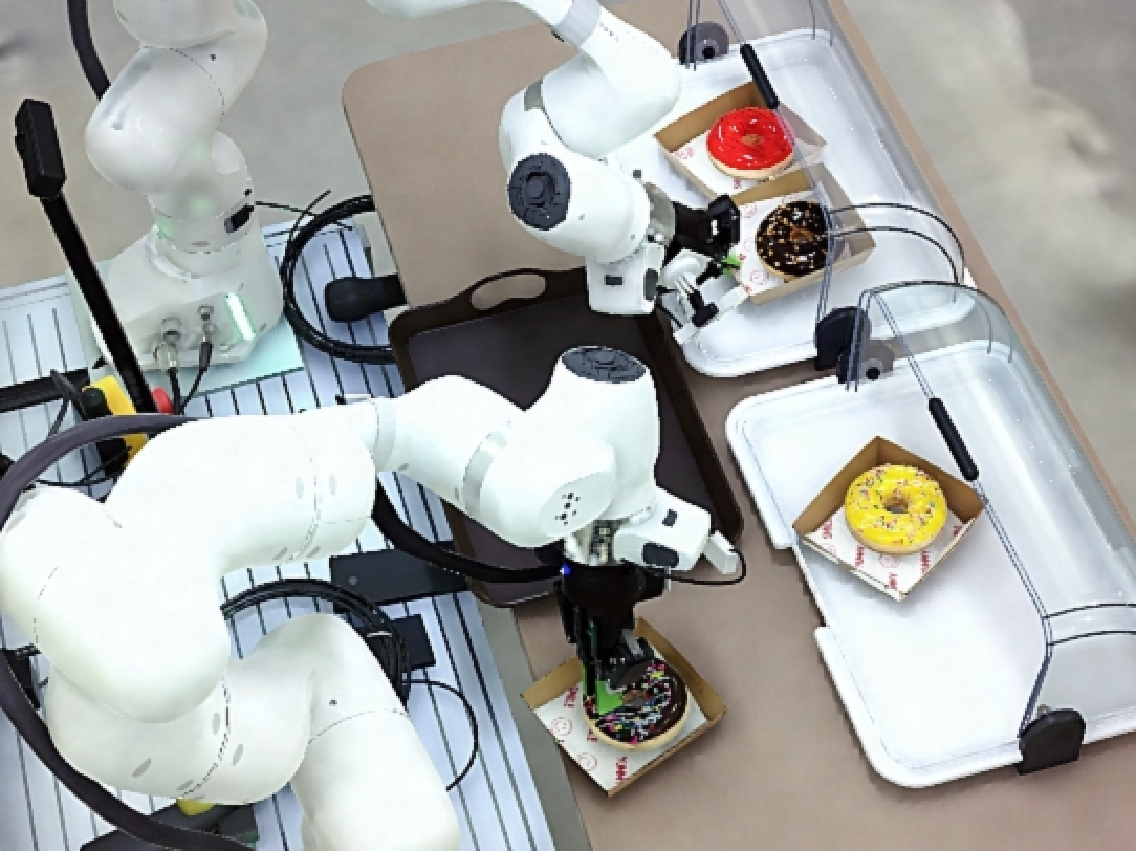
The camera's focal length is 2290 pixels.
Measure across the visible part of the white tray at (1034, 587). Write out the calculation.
Physical span ≈ 47.7 cm
Edges: (857, 308), (1058, 764)
Apparent span = sqrt((1058 - 857)^2 + (764 - 308)^2) = 498 px
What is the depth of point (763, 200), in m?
2.430
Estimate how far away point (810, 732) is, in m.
2.086
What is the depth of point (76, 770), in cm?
168.6
